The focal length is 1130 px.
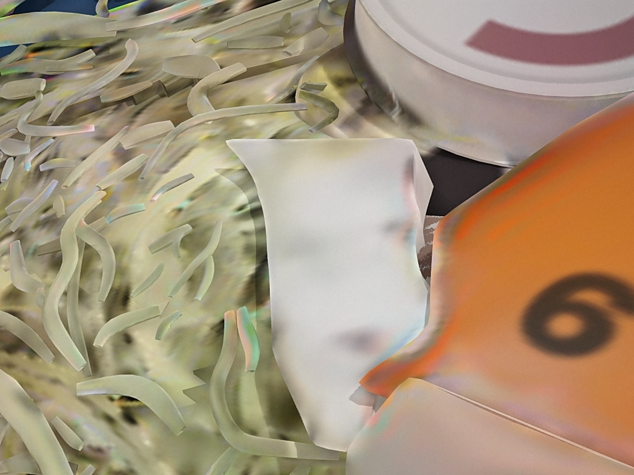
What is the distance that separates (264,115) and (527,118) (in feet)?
0.27

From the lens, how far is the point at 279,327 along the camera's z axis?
26.5 centimetres

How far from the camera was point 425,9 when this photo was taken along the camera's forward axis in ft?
1.01

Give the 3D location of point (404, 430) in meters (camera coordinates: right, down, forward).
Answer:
(0.018, 0.040, 0.234)

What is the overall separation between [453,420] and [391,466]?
0.63 inches

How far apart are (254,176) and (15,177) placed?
0.08 metres

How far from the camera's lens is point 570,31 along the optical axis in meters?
0.30

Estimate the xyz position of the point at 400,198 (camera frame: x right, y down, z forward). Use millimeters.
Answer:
(21, -10, 279)

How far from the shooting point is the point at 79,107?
1.140ft

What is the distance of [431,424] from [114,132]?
5.87 inches

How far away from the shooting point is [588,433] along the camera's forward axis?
233 mm

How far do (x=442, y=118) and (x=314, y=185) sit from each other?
0.142 ft

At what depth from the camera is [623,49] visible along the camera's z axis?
0.30 metres

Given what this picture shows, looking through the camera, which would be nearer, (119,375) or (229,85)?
(119,375)

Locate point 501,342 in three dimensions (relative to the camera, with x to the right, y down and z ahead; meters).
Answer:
(0.040, 0.023, 0.243)

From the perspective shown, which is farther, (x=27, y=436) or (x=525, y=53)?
(x=525, y=53)

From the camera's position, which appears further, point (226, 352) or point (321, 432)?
point (226, 352)

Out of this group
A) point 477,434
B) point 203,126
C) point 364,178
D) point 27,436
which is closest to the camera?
point 477,434

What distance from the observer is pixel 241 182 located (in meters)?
0.31

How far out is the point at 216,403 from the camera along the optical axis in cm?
26.3

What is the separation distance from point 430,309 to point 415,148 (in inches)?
2.20

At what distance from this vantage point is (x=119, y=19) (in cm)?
38.7

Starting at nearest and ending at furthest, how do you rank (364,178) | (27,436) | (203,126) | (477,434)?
(477,434) → (27,436) → (364,178) → (203,126)
